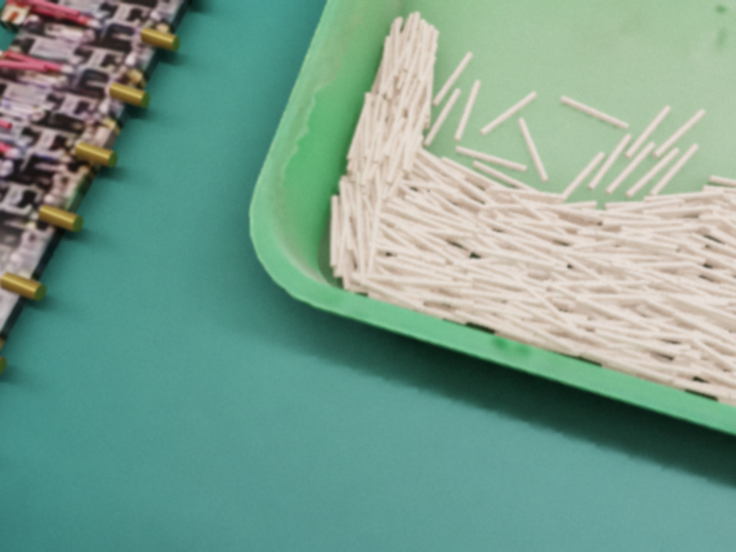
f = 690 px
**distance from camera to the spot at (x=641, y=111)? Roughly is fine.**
6 inches

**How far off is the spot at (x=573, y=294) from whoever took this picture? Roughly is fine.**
5 inches

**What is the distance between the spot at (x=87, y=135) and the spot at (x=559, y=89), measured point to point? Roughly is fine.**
4 inches

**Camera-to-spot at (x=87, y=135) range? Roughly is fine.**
6 inches

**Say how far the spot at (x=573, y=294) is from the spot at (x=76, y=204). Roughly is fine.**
4 inches

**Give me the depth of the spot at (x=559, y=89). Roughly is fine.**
6 inches

